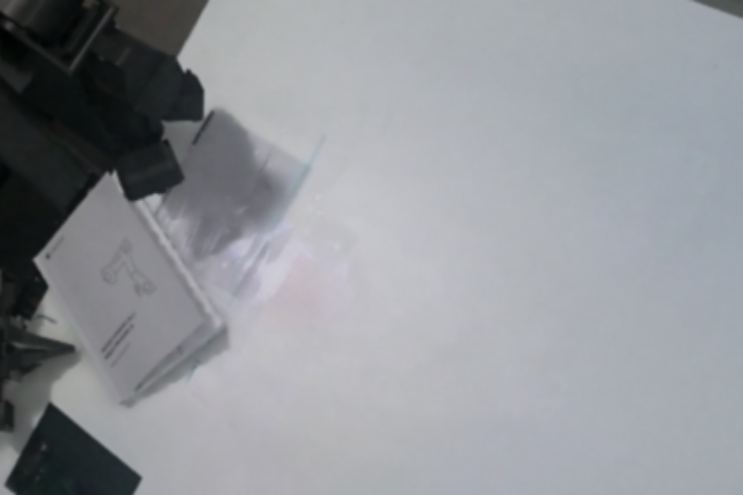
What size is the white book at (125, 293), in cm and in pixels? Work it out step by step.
True size ≈ 22.1 cm
Edge pixels: (72, 212), (174, 367)
Size in pixels = √((174 - 72)² + (367 - 212)²) = 186 px
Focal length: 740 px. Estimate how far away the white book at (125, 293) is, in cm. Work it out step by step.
Depth = focal length · true size / size in pixels = 740 · 22.1 / 186 = 87.9 cm
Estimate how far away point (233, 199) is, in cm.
84.6
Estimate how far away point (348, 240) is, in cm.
80.5
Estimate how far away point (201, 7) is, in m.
1.76
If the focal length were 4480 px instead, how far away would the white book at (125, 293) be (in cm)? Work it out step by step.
Depth = focal length · true size / size in pixels = 4480 · 22.1 / 186 = 532.3 cm
